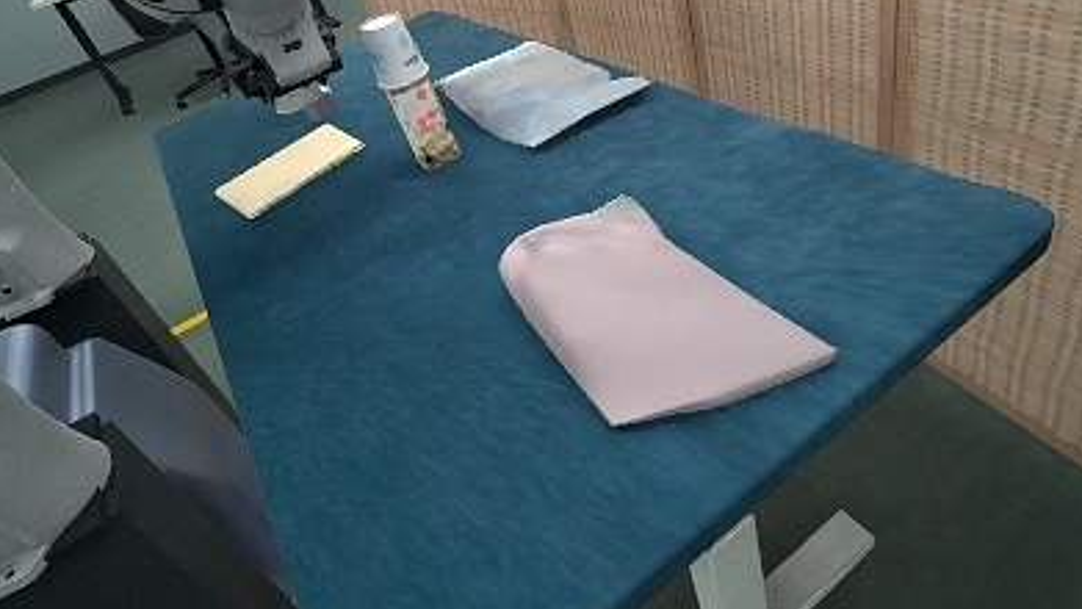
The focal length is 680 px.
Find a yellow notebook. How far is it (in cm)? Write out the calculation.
Pixel: (264, 175)
Edges: (232, 204), (347, 135)
Span in the image = √((347 - 232)² + (204 - 135)²) = 134 px
Real span ≈ 21.0 cm
Distance from the camera = focal length · real span / span in the image = 680 · 21.0 / 134 = 106.6 cm
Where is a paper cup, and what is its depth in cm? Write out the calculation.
Pixel: (391, 56)
Edges: (383, 14), (407, 85)
Span in the image = √((407 - 383)² + (85 - 14)²) = 75 px
Real span ≈ 9.8 cm
Distance from the camera = focal length · real span / span in the image = 680 · 9.8 / 75 = 88.9 cm
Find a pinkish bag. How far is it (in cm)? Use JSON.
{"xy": [607, 283], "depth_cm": 60.4}
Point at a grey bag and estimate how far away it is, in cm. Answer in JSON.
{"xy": [529, 106], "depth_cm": 98.4}
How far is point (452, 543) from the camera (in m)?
0.498
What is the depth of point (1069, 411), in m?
1.089
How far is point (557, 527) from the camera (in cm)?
48.8
